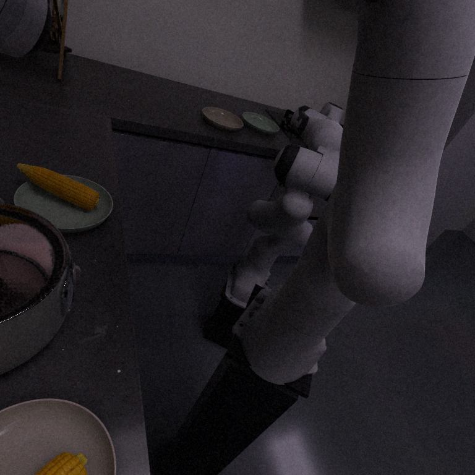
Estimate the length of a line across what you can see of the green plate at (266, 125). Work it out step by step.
Actual span ≈ 19.8 cm
Opposite edges: (242, 114), (276, 132)
Span in the image = √((276 - 242)² + (132 - 114)²) = 38 px
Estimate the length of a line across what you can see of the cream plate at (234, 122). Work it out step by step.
Actual span ≈ 20.1 cm
Opposite edges: (202, 111), (242, 127)
Span in the image = √((242 - 202)² + (127 - 111)²) = 43 px
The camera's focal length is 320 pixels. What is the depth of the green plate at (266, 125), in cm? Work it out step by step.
Distance = focal length × actual span / span in the image = 320 × 19.8 / 38 = 166.7 cm
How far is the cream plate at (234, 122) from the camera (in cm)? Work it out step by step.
Distance = focal length × actual span / span in the image = 320 × 20.1 / 43 = 149.6 cm
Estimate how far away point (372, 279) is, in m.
0.338
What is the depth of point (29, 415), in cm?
42.8
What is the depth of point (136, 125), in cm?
119.7
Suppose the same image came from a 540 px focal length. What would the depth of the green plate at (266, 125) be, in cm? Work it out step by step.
Distance = focal length × actual span / span in the image = 540 × 19.8 / 38 = 281.4 cm
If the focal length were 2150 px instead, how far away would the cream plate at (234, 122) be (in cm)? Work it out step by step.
Distance = focal length × actual span / span in the image = 2150 × 20.1 / 43 = 1005.0 cm
